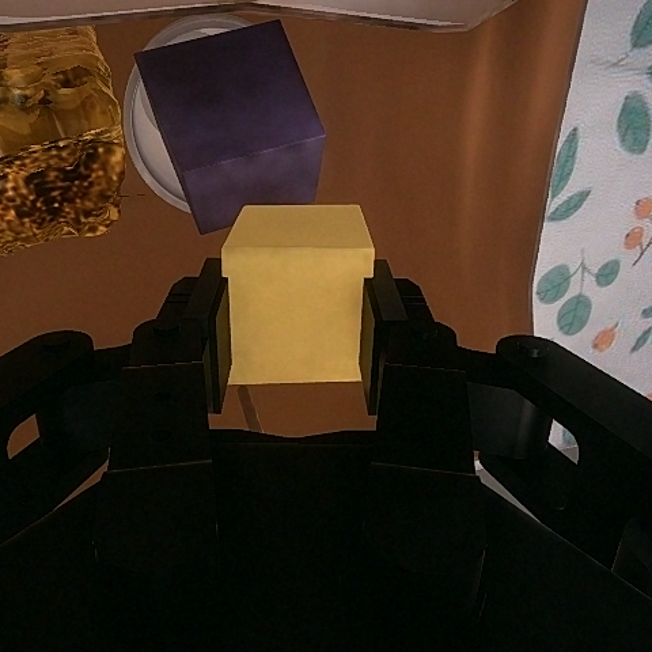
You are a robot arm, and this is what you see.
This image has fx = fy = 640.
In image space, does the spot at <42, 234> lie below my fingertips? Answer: no
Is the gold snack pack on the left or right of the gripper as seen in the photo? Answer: left
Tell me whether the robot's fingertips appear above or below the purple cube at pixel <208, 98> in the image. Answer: below
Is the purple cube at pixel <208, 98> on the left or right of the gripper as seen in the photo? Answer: left
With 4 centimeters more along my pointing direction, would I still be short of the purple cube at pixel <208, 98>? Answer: yes
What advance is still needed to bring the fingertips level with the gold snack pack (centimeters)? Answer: approx. 2.1 centimeters
